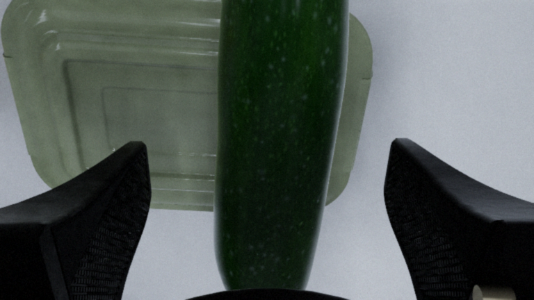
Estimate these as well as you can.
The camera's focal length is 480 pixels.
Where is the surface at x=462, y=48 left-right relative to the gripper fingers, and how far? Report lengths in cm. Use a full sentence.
For the fingers to line up with the surface at x=462, y=48, the hand should shift 9.8 cm right.
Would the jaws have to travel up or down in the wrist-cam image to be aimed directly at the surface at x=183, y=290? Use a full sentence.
As shown by the wrist cam, the gripper reaches the surface at x=183, y=290 in aim by moving down.
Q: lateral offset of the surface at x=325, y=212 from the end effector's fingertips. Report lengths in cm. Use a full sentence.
The lateral move that lines the hand up with the surface at x=325, y=212 is 3.7 cm right.
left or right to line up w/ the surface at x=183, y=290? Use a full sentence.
Compared with the jaws, the surface at x=183, y=290 is off to the left.
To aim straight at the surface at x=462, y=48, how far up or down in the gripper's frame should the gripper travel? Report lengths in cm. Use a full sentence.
In the gripper frame, the vertical correction needed to align with the surface at x=462, y=48 is 0.9 cm up.
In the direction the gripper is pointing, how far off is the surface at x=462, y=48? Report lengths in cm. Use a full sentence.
Projected onto the approach axis, the distance from the fingertips to the surface at x=462, y=48 comes to 10.2 cm.
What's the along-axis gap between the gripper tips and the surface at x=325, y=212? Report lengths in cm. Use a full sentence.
Only counting the approach direction, the surface at x=325, y=212 is forward of the fingertip plane by 11.1 cm.
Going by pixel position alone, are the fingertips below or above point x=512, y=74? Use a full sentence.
The fingertips appear below point x=512, y=74 in the photo.
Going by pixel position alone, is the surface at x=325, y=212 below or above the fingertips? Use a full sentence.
In the image, the surface at x=325, y=212 is below the fingertips.
